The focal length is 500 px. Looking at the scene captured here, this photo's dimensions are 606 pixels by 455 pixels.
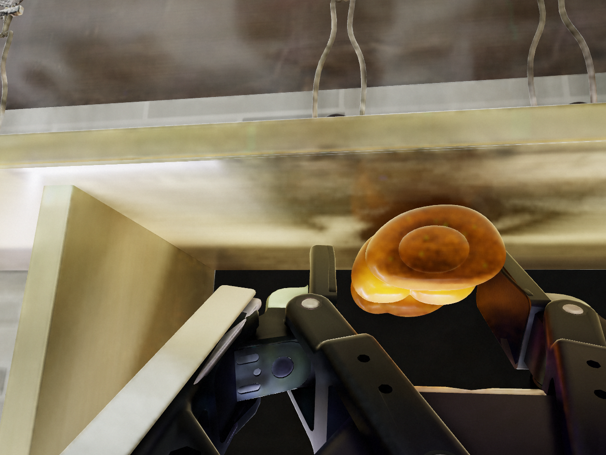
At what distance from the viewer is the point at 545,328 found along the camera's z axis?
0.118m

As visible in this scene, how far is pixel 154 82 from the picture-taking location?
12.45 inches

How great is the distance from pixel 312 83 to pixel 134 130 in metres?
0.194

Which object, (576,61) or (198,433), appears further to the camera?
(576,61)

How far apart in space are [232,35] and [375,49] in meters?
0.092

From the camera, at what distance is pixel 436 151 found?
0.108 metres

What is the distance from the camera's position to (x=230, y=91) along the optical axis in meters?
0.305

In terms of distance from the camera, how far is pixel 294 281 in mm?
240

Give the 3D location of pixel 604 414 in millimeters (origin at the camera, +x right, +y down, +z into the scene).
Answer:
(50, 31, 82)

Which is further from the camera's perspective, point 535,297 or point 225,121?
point 225,121

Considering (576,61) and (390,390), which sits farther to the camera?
(576,61)

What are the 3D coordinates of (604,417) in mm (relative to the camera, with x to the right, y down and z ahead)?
(50, 31, 82)

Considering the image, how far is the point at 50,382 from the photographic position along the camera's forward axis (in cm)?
12.4

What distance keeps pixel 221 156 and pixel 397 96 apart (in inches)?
6.65

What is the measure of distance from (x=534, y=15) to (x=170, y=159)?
0.854ft

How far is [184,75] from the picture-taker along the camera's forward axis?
1.031 feet

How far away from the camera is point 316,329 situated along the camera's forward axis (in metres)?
0.112
